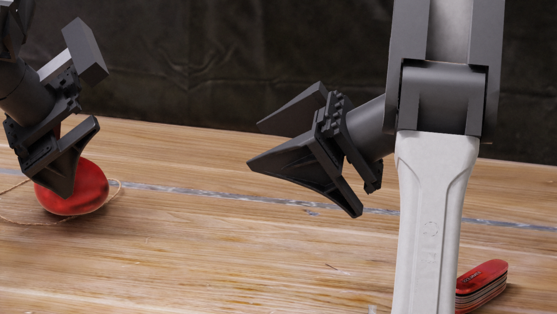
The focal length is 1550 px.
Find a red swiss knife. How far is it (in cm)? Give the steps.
Position in the image: (477, 285)
Edge pixels: (470, 269), (488, 300)
Size in pixels = sqrt((488 - 470)^2 + (300 - 269)^2) = 36 px
Real size ≈ 3.8 cm
Depth = focal length * real size / size in pixels = 1550 * 3.8 / 36 = 163.6 cm
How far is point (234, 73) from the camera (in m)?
2.179
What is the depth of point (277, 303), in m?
1.659
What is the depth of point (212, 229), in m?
1.849
